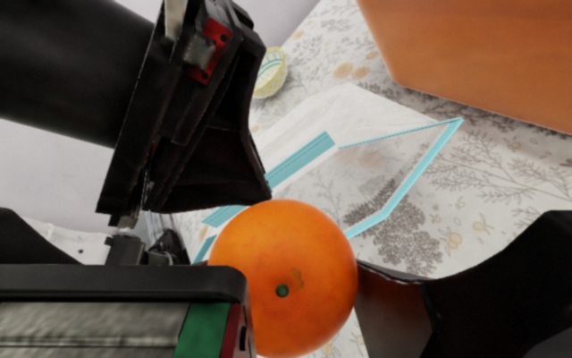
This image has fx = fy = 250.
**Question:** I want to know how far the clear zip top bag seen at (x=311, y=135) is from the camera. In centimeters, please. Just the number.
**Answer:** 24.9

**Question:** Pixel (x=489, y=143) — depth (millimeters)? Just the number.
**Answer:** 276

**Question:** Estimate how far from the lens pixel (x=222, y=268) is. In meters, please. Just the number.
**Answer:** 0.027

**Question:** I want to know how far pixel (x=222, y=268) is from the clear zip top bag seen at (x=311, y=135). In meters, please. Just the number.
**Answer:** 0.231

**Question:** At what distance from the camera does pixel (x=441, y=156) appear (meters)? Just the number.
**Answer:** 0.299

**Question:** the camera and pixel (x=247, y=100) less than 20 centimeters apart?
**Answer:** yes

